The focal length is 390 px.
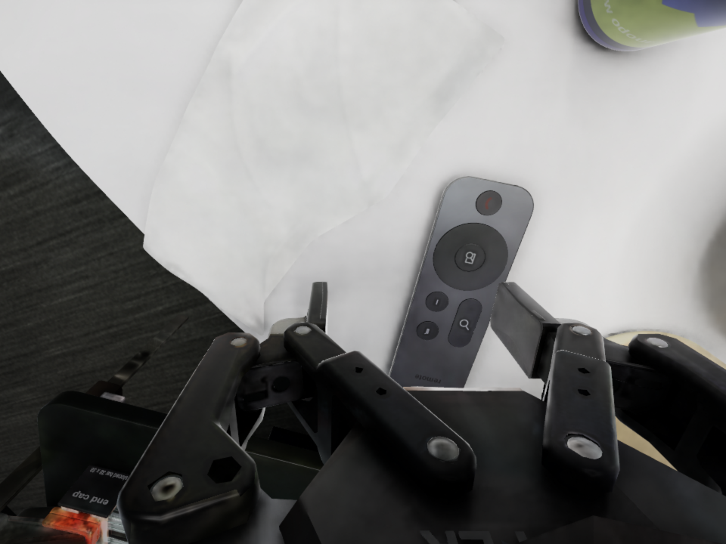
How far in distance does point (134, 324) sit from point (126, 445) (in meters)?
1.024

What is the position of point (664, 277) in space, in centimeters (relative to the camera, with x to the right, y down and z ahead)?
(16.2, 0.3, 22.8)

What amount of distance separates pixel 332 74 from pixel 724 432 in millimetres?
193

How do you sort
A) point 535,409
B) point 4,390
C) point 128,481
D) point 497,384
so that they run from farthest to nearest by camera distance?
point 4,390 > point 497,384 > point 535,409 > point 128,481

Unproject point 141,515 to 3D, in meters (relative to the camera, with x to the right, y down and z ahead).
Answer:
(-0.037, 0.040, 0.062)

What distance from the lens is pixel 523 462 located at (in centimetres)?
8.0

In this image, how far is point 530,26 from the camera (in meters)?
0.186

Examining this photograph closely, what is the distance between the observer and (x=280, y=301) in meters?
0.243

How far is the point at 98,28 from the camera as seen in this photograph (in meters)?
0.190

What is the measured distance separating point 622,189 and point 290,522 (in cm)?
22.0

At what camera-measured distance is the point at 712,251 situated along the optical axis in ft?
0.728

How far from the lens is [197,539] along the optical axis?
66 mm

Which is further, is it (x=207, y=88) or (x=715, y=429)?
(x=207, y=88)

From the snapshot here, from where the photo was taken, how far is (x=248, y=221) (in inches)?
8.79

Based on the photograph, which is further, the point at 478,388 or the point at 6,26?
the point at 6,26

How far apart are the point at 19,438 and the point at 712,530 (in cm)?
197.8

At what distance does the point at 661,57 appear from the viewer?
19.0 cm
